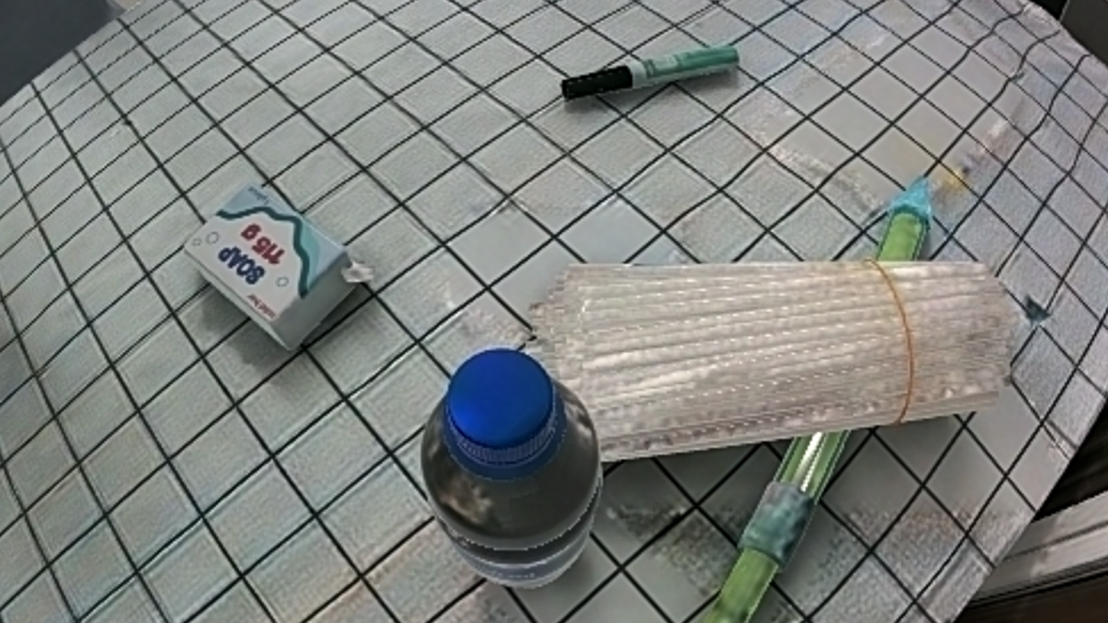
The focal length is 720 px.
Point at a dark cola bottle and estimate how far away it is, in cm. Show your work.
Location: (547, 496)
Edge pixels: (430, 503), (602, 469)
Size in pixels = √((602 − 430)² + (503 − 469)²) = 175 px
Actual size ≈ 5.0 cm
Distance from the camera = focal length × actual size / size in pixels = 720 × 5.0 / 175 = 20.6 cm
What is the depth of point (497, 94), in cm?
41.5
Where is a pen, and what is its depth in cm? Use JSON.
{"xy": [679, 67], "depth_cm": 38.8}
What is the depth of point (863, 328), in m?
0.256
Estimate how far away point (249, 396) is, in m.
0.363
